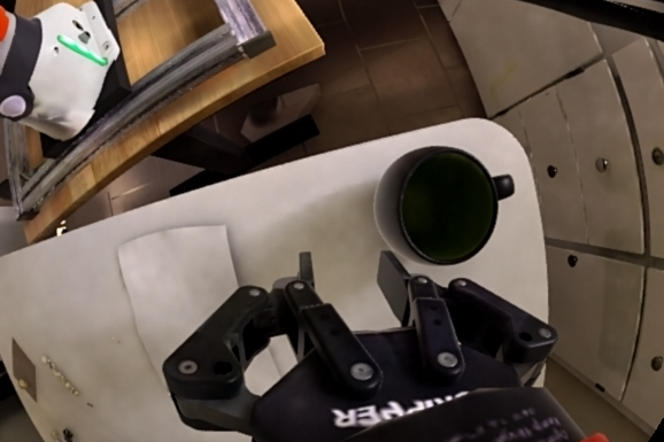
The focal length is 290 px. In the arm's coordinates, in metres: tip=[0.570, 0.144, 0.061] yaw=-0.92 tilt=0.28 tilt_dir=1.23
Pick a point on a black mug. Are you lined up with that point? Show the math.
Black mug: at (430, 185)
Spot straight below the gripper: (340, 236)
Error right in the picture ≈ 0.099 m
Error up in the picture ≈ 0.055 m
Picture right, in the arm's axes = (cos(yaw), sin(yaw)) = (cos(-0.92), sin(-0.92)) = (0.606, -0.796)
Picture up, in the arm's axes = (-sin(yaw), cos(yaw)) = (0.796, 0.606)
Move = error right × picture right + error up × picture up = 0.099 × (0.606, -0.796) + 0.055 × (0.796, 0.606) = (0.104, -0.045) m
Goal = tip + move = (0.570, 0.144) + (0.104, -0.045) = (0.674, 0.099) m
Distance to move = √(0.104² + (-0.045)²) = 0.113 m
Lined up (within 0.02 m)? 0.113 ≥ 0.02, so no
